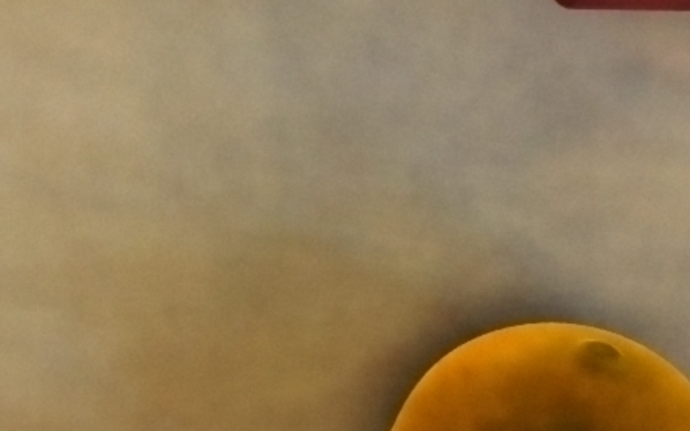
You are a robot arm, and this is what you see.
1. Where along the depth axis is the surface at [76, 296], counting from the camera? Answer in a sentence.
The depth is 18.6 cm.
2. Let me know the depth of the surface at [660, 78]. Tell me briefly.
Looks like 17.1 cm.
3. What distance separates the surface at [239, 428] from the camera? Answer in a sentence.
I'd say 20.0 cm.
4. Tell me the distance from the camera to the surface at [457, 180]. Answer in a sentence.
The surface at [457, 180] sits about 17.8 cm away.
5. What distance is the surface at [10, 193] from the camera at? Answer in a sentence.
It's about 17.6 cm away.
